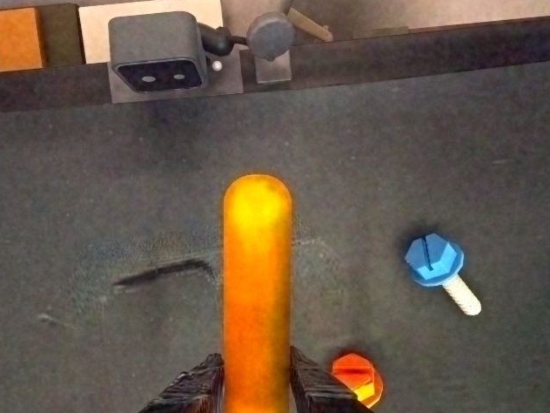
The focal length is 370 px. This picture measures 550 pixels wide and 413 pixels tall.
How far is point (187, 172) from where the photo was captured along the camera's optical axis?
0.775 ft

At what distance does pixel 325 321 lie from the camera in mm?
255

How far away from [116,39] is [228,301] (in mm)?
149

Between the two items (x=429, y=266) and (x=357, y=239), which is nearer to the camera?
(x=429, y=266)

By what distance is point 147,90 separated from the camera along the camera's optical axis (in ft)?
0.714

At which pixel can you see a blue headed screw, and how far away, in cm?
(429, 267), 22.7 cm

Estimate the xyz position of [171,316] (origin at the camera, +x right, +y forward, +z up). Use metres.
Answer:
(-0.070, 0.248, -0.072)

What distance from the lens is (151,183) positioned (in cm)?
23.6

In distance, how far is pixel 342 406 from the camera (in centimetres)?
8.6

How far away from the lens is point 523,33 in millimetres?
238

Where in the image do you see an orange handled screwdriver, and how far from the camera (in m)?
(264,344), 0.102 m

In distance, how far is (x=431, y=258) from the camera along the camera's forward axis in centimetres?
22.4

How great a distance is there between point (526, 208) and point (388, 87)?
0.124 m

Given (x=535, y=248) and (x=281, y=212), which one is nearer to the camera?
(x=281, y=212)

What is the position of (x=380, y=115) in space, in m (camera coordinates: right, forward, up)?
(0.068, 0.239, 0.060)

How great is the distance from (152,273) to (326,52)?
0.600ft

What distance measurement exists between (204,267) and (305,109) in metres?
0.122

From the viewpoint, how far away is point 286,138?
23.7 cm
